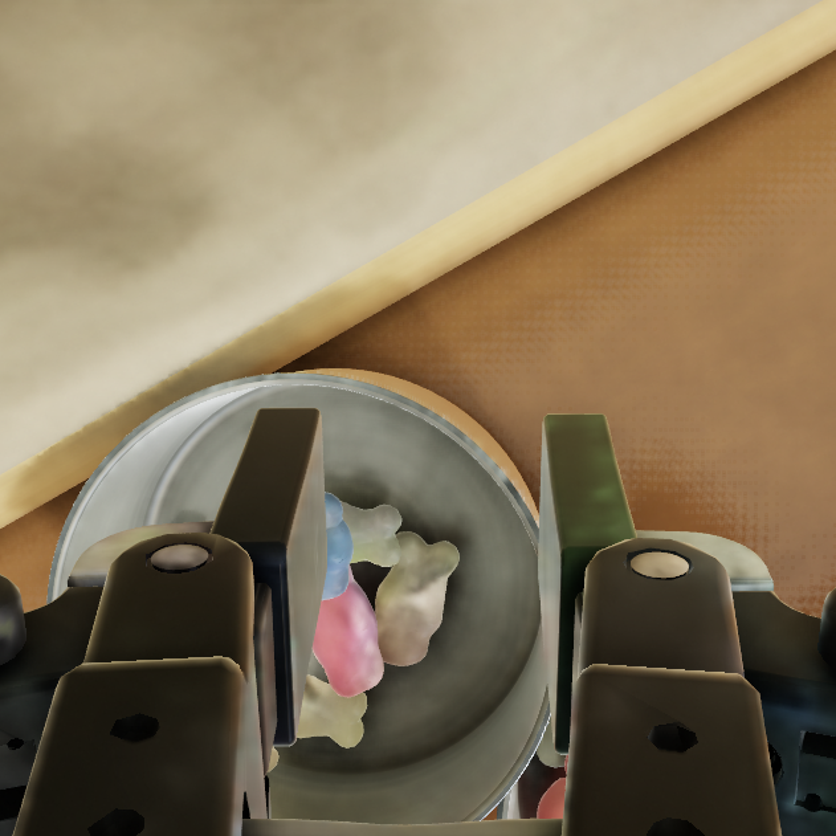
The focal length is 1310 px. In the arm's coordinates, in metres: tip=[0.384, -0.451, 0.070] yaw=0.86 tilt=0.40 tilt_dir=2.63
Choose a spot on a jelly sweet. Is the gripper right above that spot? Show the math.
Jelly sweet: pixel (408, 607)
Going straight down, the gripper lands at: (477, 470)
Gap right in the picture ≈ -0.012 m
Gap up in the picture ≈ -0.024 m
Picture right, in the arm's axes = (cos(yaw), sin(yaw)) = (cos(0.86), sin(0.86)) = (0.652, 0.758)
Picture up, in the arm's axes = (-sin(yaw), cos(yaw)) = (-0.758, 0.652)
Move = gap right * picture right + gap up * picture up = -0.012 * (0.652, 0.758) + (-0.024) * (-0.758, 0.652) = (0.010, -0.025) m
Target = tip + move = (0.384, -0.451) + (0.010, -0.025) = (0.394, -0.476) m
Distance to move = sqrt(0.010^2 + (-0.025)^2) = 0.027 m
Lined up (within 0.02 m)? 0.027 >= 0.02, so no
